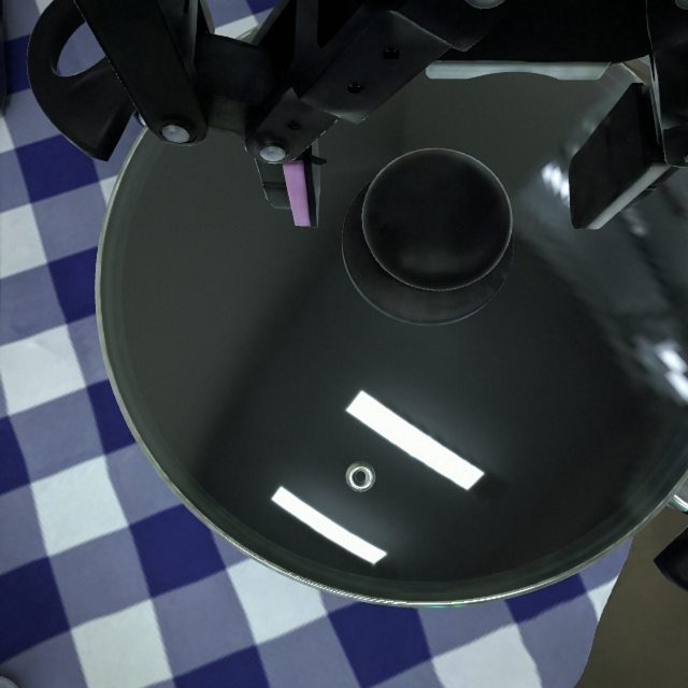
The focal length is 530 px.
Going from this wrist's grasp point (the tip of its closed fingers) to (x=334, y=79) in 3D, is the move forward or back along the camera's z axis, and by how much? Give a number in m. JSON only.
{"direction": "back", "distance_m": 0.082}

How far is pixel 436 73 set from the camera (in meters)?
0.090

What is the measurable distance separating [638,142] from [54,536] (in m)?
0.318

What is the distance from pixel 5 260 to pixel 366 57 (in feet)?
1.039

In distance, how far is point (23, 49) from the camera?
34.7 cm

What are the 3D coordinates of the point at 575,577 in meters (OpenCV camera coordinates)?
(0.125, 0.126, 0.284)

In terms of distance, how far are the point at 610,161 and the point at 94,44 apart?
351 mm

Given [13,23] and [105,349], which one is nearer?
[105,349]

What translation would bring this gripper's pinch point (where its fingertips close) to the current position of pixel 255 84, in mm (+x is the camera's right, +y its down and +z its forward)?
(-47, -11, -61)

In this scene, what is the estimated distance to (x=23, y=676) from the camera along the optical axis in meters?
0.273

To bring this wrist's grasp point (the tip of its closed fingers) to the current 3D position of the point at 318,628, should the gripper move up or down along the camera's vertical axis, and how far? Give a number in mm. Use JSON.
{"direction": "down", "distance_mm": 191}

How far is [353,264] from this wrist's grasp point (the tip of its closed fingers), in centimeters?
3.3

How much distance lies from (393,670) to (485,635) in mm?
51

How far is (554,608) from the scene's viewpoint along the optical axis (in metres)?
0.281

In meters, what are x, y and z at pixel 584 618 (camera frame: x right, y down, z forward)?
(0.127, 0.146, 0.279)

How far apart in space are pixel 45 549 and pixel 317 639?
0.154 metres

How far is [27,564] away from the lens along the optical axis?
284 mm

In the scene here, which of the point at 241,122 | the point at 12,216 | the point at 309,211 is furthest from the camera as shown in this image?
the point at 12,216

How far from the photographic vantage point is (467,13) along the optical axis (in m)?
0.067

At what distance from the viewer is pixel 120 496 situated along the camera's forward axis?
0.955 feet

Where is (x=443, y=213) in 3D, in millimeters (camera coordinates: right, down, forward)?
(29, -38, 153)

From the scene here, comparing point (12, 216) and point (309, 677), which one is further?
point (12, 216)

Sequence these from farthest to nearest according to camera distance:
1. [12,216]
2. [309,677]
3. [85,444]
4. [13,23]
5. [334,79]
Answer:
[13,23] → [12,216] → [85,444] → [309,677] → [334,79]

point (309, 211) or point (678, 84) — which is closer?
point (678, 84)

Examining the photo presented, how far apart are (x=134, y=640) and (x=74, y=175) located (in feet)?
0.893

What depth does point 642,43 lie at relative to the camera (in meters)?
0.084

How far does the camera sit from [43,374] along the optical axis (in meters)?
0.304
